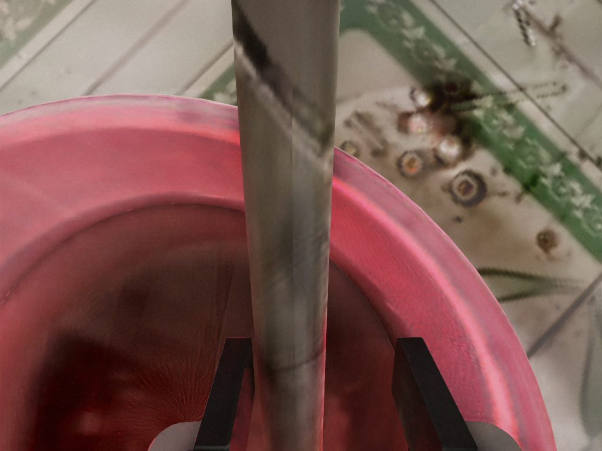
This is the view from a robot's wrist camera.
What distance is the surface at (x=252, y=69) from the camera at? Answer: 8.3 centimetres.
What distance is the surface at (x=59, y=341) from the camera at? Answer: 16.8 centimetres.
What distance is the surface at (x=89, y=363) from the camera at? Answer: 16.8 centimetres.
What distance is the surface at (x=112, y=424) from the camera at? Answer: 16.8 centimetres.
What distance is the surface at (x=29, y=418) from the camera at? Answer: 16.7 centimetres.
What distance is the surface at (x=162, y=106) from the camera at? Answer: 11.1 centimetres.
